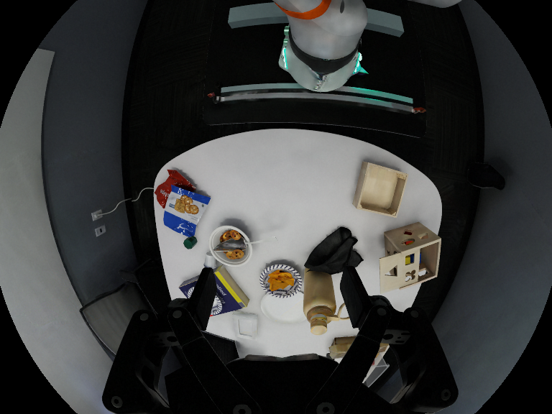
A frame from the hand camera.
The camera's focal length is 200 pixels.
Range to the open wooden box @ [376, 193]? Give it in mm.
Answer:
Roughly 544 mm
the wooden shape sorter cube @ [397, 276] further from lens than the blue snack bag @ [177, 204]
Reply YES or NO.
Answer:
NO
The black cloth @ [338, 253] or the tan water bottle @ [325, 295], which one's closer?
Answer:
The tan water bottle
distance from camera to the surface at [384, 126]? Give it in mm.
Answer:
Roughly 415 mm
What's the range from the camera to the cake server @ [238, 243]? Give it in mm.
Answer:
Roughly 608 mm
